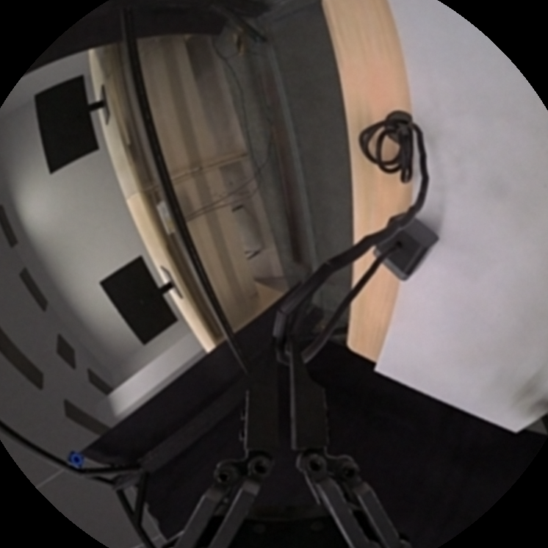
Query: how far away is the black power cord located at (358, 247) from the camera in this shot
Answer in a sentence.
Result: It's roughly 4.2 inches from the lens.
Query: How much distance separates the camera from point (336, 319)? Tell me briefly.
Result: Depth: 7.0 inches.
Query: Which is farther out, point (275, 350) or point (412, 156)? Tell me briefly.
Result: Point (412, 156), by depth.
